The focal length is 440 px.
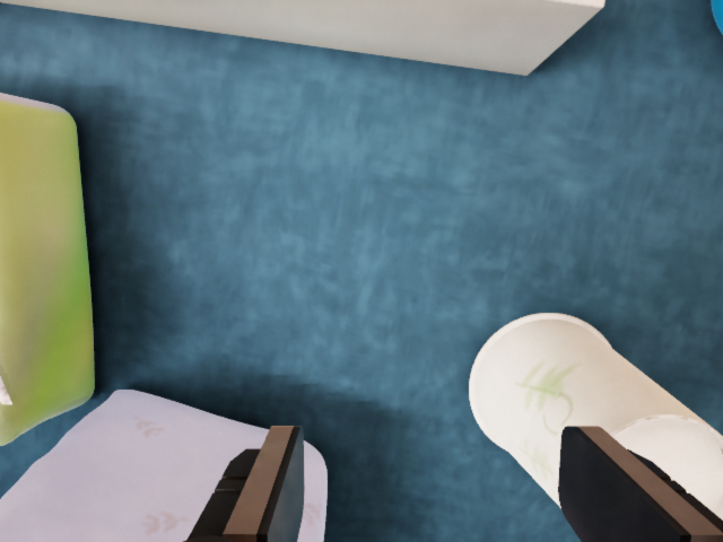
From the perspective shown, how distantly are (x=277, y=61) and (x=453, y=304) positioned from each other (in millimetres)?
139

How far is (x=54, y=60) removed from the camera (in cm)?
19.8

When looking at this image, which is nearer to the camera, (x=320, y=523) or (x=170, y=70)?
(x=320, y=523)

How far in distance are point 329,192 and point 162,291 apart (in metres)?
0.09

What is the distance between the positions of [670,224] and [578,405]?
0.383ft

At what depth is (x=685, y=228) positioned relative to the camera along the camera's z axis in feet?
0.68

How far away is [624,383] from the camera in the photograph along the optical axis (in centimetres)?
14.9

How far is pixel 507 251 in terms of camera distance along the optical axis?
0.687ft

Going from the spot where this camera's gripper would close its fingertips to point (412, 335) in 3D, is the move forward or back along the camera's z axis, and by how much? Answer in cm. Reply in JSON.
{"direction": "forward", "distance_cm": 11.3}

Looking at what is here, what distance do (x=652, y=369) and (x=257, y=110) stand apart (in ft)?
0.75

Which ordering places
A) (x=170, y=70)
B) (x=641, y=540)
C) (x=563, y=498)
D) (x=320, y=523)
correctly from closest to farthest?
(x=641, y=540) → (x=563, y=498) → (x=320, y=523) → (x=170, y=70)

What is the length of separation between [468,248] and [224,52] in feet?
0.47

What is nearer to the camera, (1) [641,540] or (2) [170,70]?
(1) [641,540]

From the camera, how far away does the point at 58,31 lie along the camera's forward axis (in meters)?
0.20

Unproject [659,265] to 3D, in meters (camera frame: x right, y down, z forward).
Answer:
(0.142, -0.002, 0.211)

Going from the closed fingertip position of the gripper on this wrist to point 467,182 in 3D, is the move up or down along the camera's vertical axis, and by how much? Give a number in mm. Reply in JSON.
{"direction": "up", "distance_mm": 87}

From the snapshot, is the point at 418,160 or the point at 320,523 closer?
the point at 320,523

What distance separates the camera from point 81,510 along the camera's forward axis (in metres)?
0.14

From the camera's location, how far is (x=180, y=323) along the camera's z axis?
0.21m

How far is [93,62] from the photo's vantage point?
19.8 centimetres

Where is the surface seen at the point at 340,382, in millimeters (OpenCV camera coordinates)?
(-10, 55, 217)

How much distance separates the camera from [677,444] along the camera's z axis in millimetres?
138

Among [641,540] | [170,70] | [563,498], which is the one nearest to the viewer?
[641,540]

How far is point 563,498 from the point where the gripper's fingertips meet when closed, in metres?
0.03

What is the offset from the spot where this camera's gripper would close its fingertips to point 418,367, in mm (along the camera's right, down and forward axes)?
(12, 2, 115)

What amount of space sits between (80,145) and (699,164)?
0.29m

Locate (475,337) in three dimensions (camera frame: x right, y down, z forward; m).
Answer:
(0.055, 0.032, 0.215)
